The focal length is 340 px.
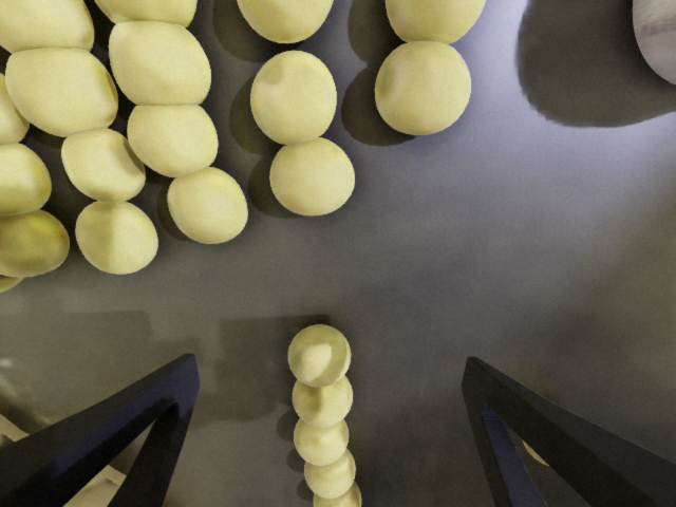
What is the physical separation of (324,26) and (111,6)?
7.0 cm

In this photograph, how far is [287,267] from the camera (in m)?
0.169

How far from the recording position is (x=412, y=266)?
0.167 m

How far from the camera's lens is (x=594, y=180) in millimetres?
148

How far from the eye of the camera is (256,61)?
13.2cm

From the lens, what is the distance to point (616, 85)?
0.132 m

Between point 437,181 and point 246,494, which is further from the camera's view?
point 246,494

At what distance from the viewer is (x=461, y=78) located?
0.113 metres

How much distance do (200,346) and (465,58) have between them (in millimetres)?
191

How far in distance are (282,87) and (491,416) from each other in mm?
123

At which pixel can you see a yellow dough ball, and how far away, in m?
(324, 359), 0.162 m

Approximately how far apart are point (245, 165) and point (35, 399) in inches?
8.22

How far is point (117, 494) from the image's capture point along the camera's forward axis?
0.277 ft

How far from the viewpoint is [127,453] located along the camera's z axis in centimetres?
23.1

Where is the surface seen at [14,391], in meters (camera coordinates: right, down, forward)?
(-0.202, 0.086, 0.209)

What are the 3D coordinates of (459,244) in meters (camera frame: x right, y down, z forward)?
(0.059, -0.004, 0.162)

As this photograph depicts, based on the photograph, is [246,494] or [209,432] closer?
[209,432]

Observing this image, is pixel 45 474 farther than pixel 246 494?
No
